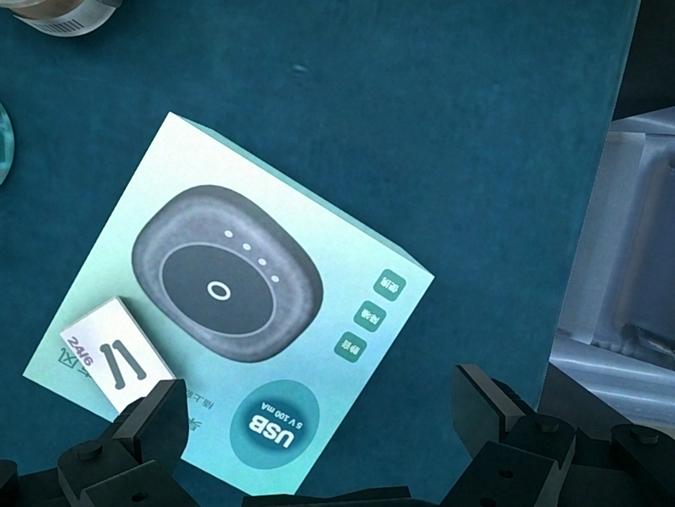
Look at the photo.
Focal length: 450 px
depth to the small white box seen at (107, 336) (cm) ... 22.1
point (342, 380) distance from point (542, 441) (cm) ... 16.0
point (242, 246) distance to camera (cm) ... 23.5
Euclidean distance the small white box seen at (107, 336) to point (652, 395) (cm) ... 83.2
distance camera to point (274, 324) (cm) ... 24.1
